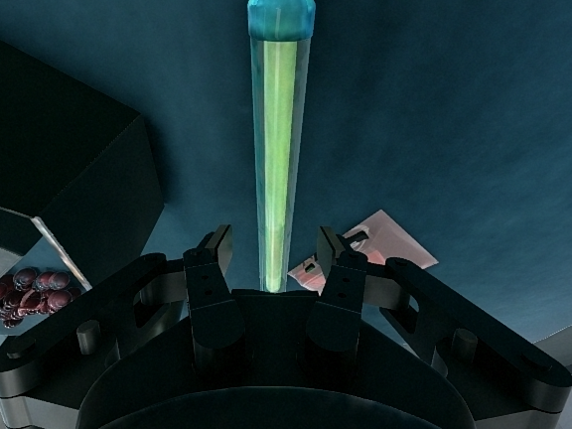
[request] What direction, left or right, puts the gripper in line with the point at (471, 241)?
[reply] right
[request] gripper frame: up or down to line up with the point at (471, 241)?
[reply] down
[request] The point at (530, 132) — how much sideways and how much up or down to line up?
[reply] 17.5 cm right, then 6.7 cm up
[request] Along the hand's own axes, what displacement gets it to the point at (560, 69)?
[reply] 16.5 cm right, then 10.2 cm up, then 1.5 cm forward
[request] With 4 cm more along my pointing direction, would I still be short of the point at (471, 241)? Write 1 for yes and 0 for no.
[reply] 1
